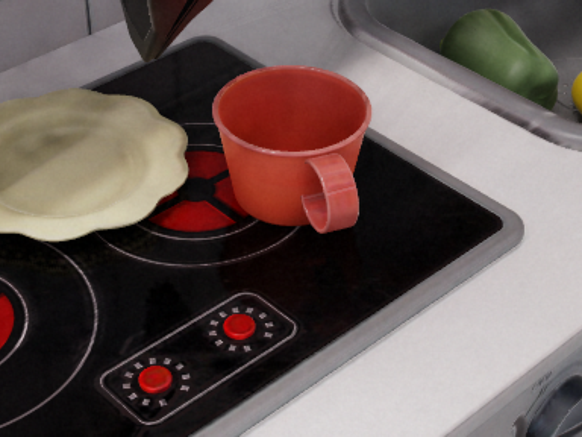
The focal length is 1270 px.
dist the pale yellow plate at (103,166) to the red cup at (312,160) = 3.9 inches
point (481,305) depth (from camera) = 17.8 inches
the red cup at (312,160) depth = 17.6 inches
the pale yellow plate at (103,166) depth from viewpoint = 19.8 inches
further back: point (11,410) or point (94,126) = point (94,126)
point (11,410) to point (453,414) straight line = 5.6 inches
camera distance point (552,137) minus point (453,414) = 4.6 inches
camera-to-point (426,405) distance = 16.3 inches
